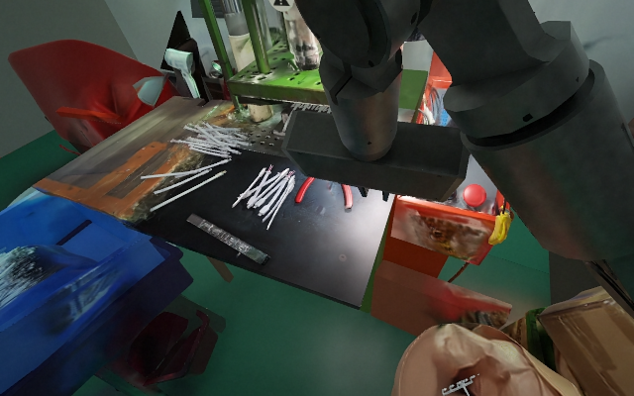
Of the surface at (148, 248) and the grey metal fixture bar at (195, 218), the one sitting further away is the surface at (148, 248).
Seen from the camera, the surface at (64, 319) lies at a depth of 597 mm.
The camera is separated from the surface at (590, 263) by 237 mm.
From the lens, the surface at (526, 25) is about 119 mm away.
